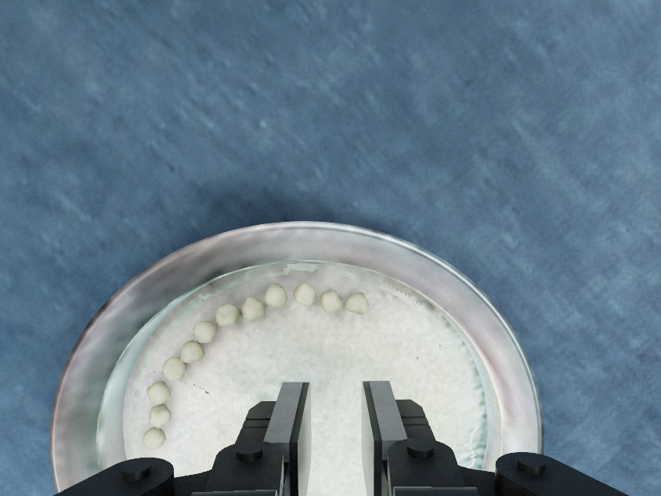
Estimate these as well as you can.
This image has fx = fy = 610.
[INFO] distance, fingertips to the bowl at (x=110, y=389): 7 centimeters
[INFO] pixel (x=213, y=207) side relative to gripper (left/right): left
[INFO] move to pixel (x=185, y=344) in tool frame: left 4 centimeters / up 1 centimeter / forward 3 centimeters
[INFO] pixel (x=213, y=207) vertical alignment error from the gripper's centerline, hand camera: up 5 centimeters
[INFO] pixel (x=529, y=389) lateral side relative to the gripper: right
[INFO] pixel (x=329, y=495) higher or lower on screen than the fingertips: lower
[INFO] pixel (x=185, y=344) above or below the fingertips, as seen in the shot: above
